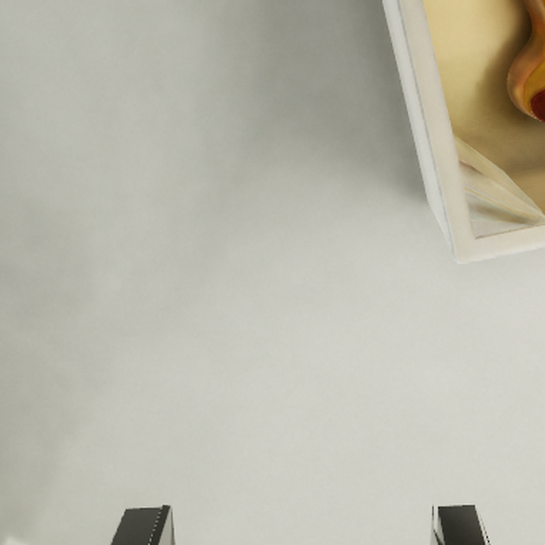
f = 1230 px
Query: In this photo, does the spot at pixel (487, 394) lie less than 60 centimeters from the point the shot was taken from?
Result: Yes.
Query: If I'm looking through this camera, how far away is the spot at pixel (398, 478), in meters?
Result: Maybe 0.306 meters.
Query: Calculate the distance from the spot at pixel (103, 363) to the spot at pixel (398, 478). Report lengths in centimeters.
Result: About 7.9 centimeters.
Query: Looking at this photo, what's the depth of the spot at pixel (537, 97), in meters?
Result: 0.266 meters or so.
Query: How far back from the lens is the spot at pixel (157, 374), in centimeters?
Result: Maybe 30.4 centimeters.
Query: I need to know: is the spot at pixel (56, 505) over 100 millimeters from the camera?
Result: Yes.
